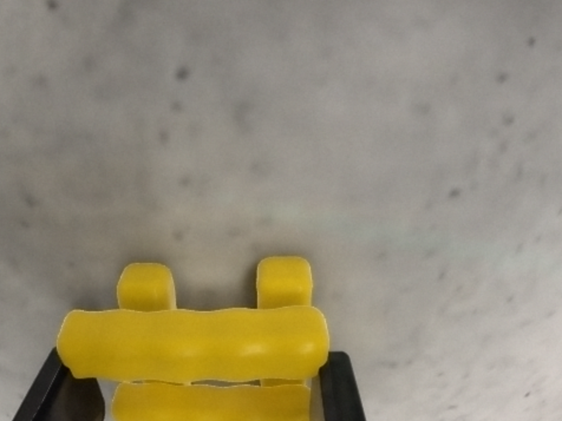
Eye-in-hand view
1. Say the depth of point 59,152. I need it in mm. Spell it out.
eighty millimetres
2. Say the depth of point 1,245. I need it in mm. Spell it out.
ninety-one millimetres
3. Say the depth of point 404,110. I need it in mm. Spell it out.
seventy-eight millimetres
